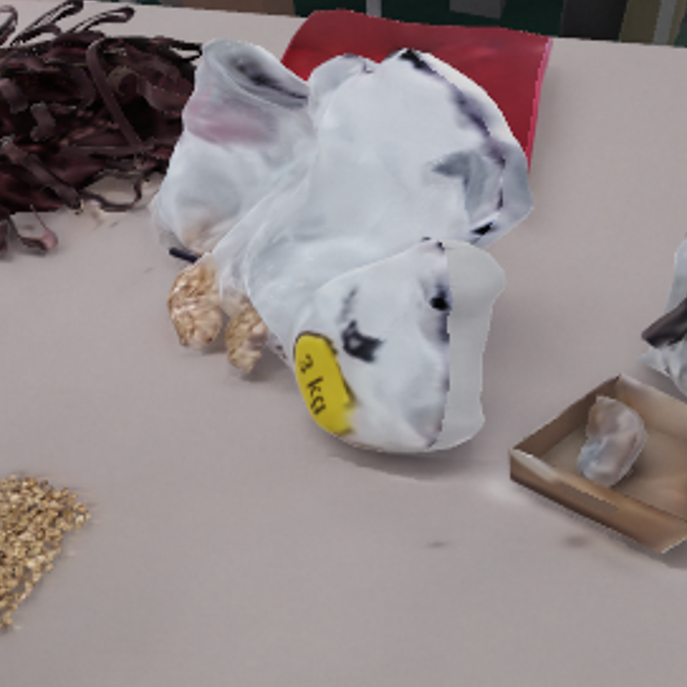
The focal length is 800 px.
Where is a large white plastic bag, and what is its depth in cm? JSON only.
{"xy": [274, 165], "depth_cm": 93.6}
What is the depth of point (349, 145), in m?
0.771
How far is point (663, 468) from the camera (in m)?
0.745
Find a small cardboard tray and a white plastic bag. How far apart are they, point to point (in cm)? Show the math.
Small cardboard tray: at (685, 460), depth ~ 75.2 cm
White plastic bag: at (428, 329), depth ~ 70.3 cm
Offset across the image ~ 26.9 cm
Depth offset = 75.2 - 70.3 = 4.9 cm
Straight-line distance = sqrt(offset across the image**2 + depth offset**2) = sqrt(26.9**2 + 4.9**2) = 27.3 cm
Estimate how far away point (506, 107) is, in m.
1.151
